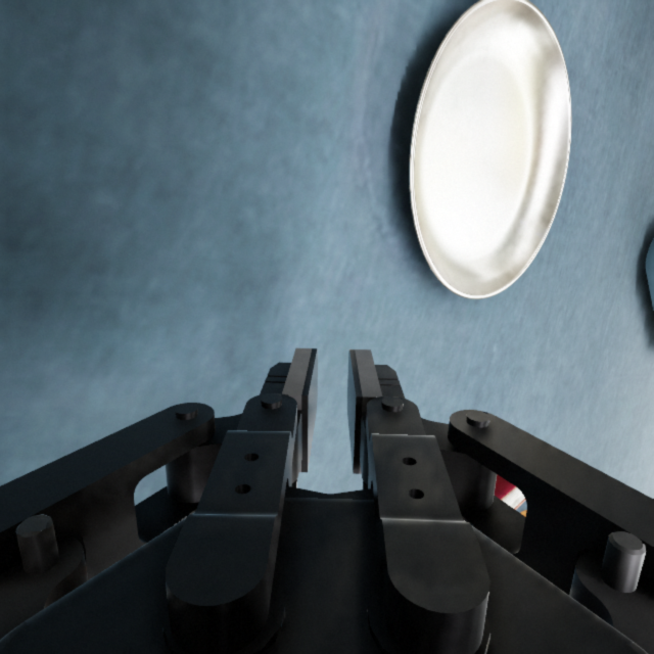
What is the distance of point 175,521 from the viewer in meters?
0.11

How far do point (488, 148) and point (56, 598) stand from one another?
259mm

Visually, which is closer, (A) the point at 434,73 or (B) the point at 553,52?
(A) the point at 434,73

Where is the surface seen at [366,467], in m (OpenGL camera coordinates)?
(0.009, -0.033, -0.119)

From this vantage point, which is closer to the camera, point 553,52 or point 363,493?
point 363,493

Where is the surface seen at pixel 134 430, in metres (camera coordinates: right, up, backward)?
(-0.040, -0.022, -0.105)

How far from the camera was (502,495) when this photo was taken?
12.60 inches

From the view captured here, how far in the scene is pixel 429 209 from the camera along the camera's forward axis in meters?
0.24

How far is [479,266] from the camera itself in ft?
0.91

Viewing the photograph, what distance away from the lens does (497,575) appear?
0.07 metres

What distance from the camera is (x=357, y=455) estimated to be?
0.423ft

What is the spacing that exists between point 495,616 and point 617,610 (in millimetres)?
23

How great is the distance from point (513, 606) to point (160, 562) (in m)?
0.05

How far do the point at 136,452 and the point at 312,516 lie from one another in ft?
0.12

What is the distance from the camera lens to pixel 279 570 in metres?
0.07

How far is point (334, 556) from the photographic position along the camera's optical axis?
0.07 metres

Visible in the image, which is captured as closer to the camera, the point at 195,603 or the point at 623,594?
the point at 195,603

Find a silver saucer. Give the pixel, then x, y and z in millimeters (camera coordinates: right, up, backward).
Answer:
(480, 196), at (81, 69, -266)
